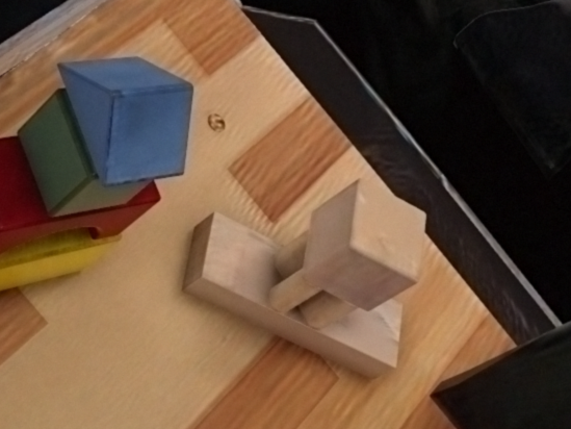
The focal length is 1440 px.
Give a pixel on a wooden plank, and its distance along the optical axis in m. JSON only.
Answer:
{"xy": [364, 345], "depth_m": 0.544}

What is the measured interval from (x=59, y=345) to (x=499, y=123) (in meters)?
0.334

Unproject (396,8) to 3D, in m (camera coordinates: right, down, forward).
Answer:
(0.056, -0.103, 0.725)

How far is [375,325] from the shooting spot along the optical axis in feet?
1.809

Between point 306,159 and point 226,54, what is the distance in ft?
0.176

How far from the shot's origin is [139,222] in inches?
20.68

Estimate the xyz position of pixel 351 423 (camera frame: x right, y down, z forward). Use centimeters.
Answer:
(2.5, 7.9, 54.4)

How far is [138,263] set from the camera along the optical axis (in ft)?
1.697

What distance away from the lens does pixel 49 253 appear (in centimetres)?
46.2

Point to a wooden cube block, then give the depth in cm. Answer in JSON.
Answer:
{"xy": [359, 238], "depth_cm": 48.6}

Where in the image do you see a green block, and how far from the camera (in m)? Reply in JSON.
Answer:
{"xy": [41, 145], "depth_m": 0.425}

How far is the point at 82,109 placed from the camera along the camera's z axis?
1.346ft

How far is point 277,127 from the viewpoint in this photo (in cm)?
58.6

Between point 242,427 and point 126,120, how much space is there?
0.502ft

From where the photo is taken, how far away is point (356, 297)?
50.8 centimetres

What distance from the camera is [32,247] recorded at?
0.459 metres

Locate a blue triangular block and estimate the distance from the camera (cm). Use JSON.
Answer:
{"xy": [137, 122], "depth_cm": 40.8}
